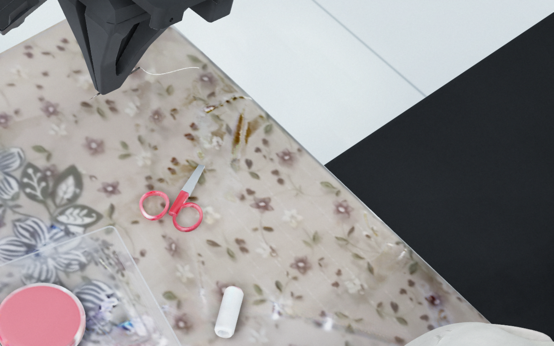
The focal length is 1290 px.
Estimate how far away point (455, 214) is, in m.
1.35
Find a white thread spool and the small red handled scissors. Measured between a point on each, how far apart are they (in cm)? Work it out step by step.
White thread spool: at (231, 314), depth: about 70.0 cm
Small red handled scissors: at (197, 173), depth: about 76.5 cm
Offset across the image: about 8.0 cm
Depth offset = 76.5 - 70.0 = 6.5 cm
Distance = sqrt(offset across the image^2 + depth offset^2) = sqrt(8.0^2 + 6.5^2) = 10.3 cm
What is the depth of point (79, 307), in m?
0.69
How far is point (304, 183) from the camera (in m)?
0.78
